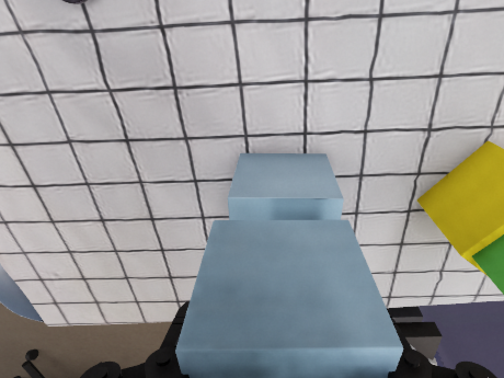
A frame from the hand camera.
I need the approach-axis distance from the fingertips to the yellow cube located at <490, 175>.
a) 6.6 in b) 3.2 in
b)
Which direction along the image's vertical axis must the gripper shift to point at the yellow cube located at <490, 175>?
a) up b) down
a)
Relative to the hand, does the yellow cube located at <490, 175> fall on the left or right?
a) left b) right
b)
